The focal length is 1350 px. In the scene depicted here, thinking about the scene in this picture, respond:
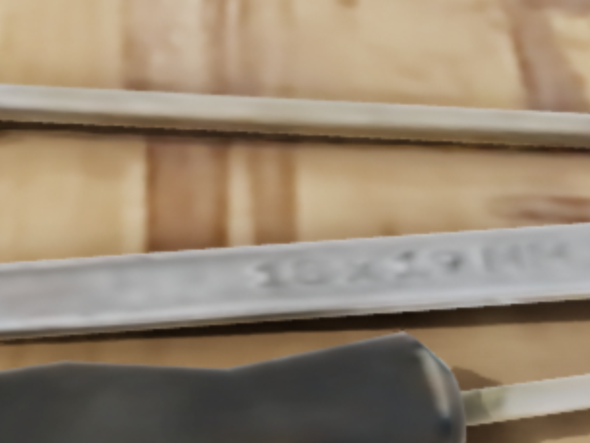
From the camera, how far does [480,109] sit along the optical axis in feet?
0.98

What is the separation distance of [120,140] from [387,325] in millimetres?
68

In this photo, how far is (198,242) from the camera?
0.28 m

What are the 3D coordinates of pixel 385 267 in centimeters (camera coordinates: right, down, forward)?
(1.8, 0.9, 26.5)

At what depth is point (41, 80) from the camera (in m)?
0.29

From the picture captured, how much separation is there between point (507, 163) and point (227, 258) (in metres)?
0.07

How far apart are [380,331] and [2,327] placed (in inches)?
2.97

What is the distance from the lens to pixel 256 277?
26.1 cm

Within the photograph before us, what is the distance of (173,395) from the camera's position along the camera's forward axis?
0.730 ft

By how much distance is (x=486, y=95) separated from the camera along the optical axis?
312 mm

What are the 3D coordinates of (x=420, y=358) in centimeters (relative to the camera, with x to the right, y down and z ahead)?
(2.2, 2.4, 23.7)

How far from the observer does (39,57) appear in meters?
0.29

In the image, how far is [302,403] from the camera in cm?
22.8

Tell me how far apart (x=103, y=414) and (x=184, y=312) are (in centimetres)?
4.4

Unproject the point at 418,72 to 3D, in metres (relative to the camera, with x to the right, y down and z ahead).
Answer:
(0.028, -0.034, 0.312)

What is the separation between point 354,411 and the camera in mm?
230
